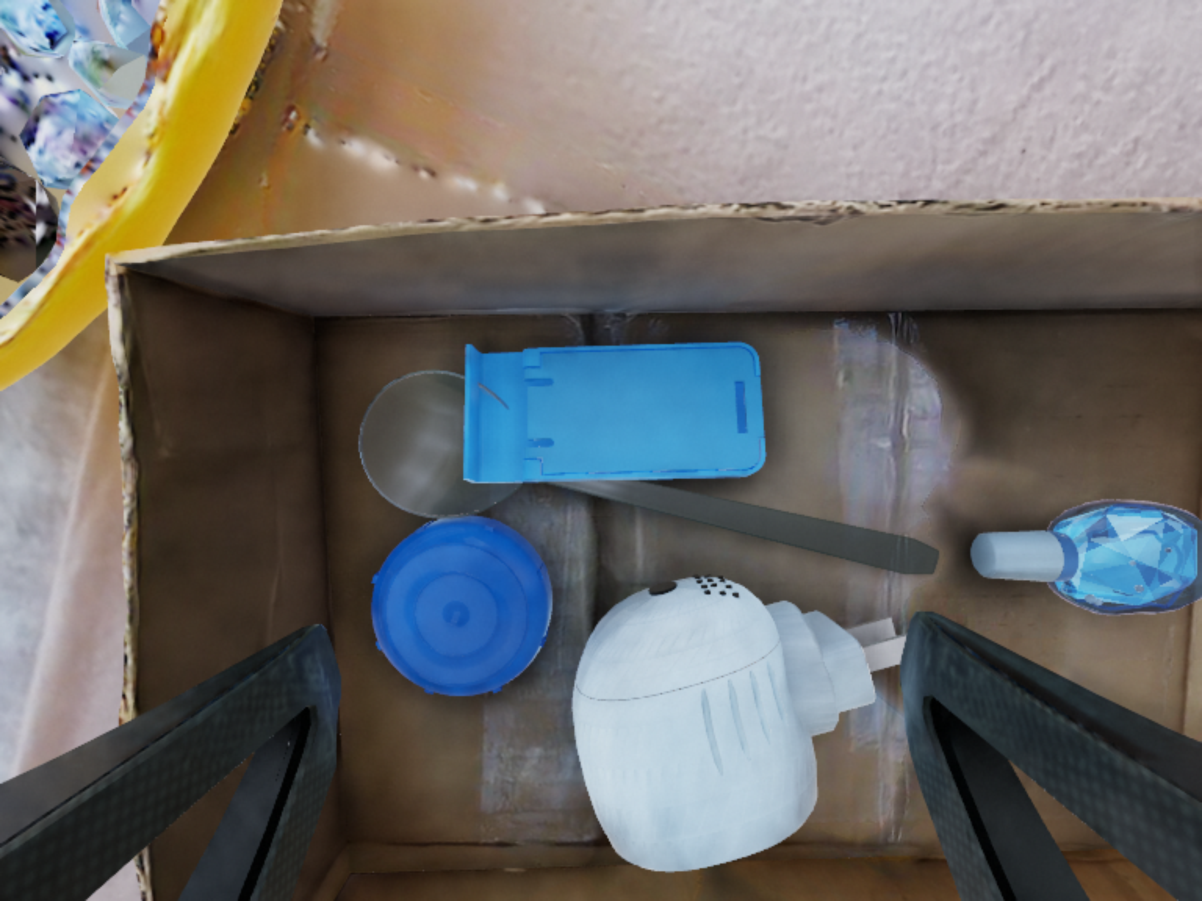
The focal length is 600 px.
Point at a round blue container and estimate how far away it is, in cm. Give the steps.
Position in the image: (429, 615)
Edge pixels: (371, 606), (552, 606)
Size in pixels = 552 - 371 = 181 px
Physical size: about 4.9 cm
Depth = focal length * physical size / size in pixels = 600 * 4.9 / 181 = 16.2 cm
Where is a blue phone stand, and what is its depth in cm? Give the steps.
Position in the image: (634, 388)
Edge pixels: (465, 413), (762, 411)
Size in pixels = sqrt((762 - 465)^2 + (413 - 411)^2) = 297 px
Physical size: about 7.9 cm
Depth = focal length * physical size / size in pixels = 600 * 7.9 / 297 = 16.0 cm
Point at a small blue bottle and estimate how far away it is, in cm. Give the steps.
Position in the image: (1144, 570)
Edge pixels: (1123, 500), (1123, 614)
Size in pixels = 614 - 500 = 114 px
Physical size: about 3.0 cm
Depth = focal length * physical size / size in pixels = 600 * 3.0 / 114 = 15.8 cm
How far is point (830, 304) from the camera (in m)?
0.160
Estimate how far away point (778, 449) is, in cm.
17.0
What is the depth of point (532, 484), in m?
0.173
